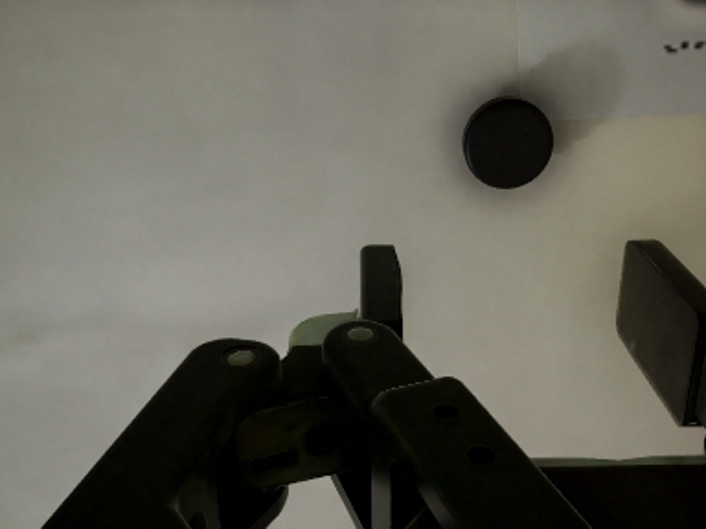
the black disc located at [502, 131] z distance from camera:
188 millimetres
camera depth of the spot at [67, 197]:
202 millimetres
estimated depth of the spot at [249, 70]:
190 millimetres
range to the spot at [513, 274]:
212 millimetres
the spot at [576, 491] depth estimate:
93 millimetres
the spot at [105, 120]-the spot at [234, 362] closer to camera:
the spot at [234, 362]
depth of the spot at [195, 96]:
192 millimetres
